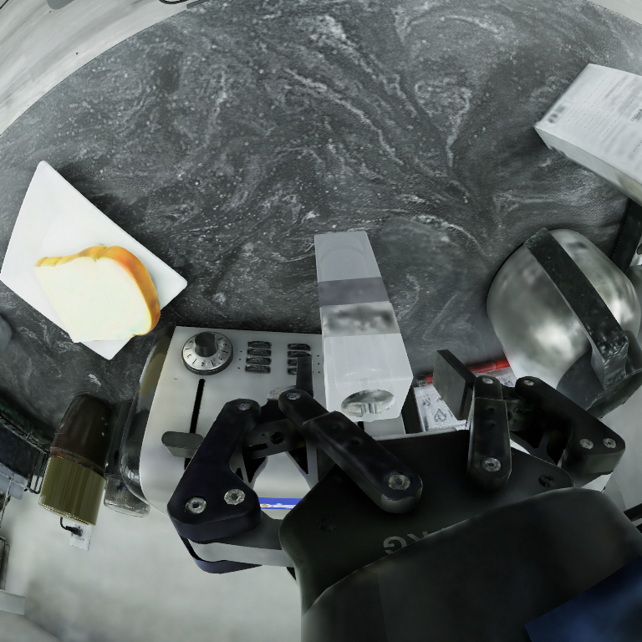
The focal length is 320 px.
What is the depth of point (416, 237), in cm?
27.1
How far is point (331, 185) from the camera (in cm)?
23.4
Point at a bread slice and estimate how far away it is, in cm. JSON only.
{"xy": [88, 292], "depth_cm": 25.0}
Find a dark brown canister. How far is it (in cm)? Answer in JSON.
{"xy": [94, 425], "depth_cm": 40.5}
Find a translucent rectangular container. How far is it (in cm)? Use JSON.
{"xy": [369, 348], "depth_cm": 17.3}
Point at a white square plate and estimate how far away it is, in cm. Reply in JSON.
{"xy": [73, 219], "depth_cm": 21.9}
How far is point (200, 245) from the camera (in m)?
0.264
